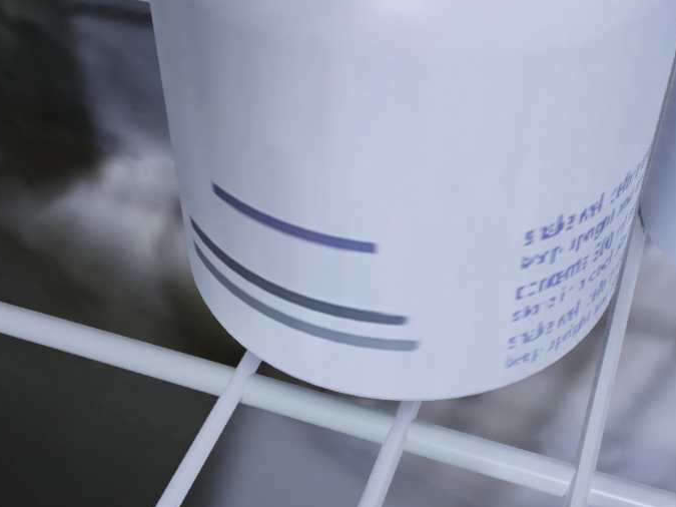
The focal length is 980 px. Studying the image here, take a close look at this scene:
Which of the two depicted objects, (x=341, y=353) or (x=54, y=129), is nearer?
(x=341, y=353)

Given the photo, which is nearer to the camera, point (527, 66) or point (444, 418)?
point (527, 66)

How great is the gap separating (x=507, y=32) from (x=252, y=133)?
0.034 metres

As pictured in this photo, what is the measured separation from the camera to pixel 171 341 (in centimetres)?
53.2

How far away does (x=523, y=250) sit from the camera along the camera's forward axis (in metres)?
0.131

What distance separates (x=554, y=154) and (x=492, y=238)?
1.4 centimetres

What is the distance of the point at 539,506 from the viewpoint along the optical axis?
1.614 feet

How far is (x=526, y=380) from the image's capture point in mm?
438

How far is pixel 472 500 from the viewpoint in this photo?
0.512 metres

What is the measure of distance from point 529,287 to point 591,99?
2.9cm

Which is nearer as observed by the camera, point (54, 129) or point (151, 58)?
point (151, 58)

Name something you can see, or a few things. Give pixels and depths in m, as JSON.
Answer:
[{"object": "white tub", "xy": [459, 132], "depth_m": 0.115}]

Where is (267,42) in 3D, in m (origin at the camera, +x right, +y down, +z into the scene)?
(-0.008, -0.024, 0.113)

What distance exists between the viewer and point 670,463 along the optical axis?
0.434m

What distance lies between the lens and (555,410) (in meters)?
0.442

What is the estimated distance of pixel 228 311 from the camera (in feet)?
0.503

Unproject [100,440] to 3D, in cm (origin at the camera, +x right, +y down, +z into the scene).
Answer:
(-15.4, 12.2, 63.7)

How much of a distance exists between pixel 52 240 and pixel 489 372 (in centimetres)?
41.1
